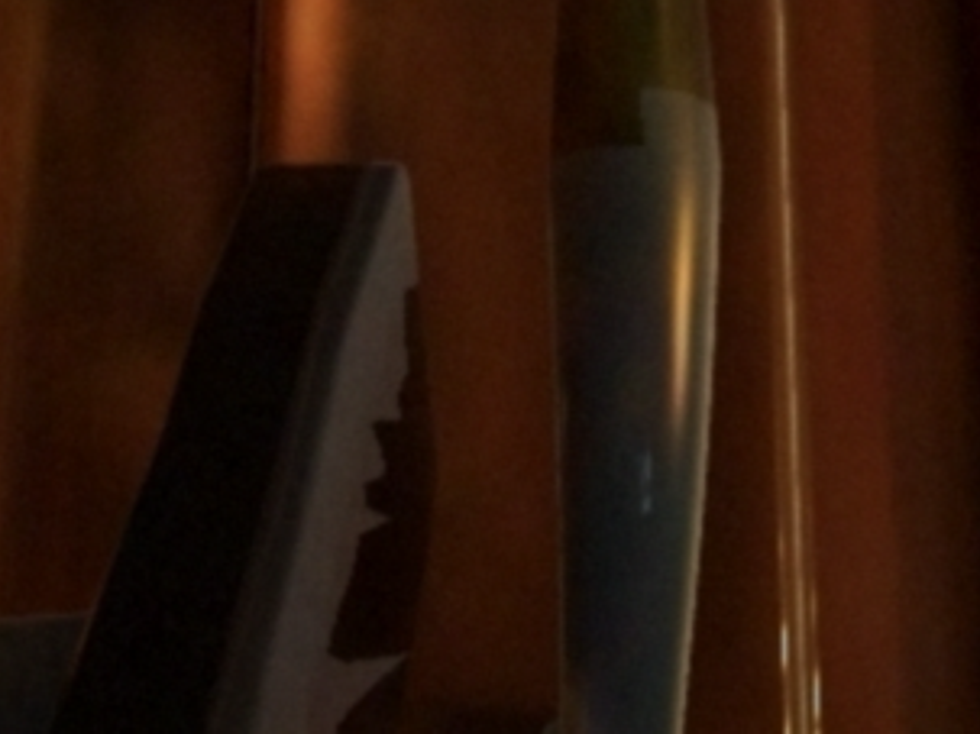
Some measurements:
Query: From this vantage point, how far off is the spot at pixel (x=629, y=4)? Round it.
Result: 0.11 meters
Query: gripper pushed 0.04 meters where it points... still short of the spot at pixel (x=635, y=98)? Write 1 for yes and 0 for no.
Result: 0
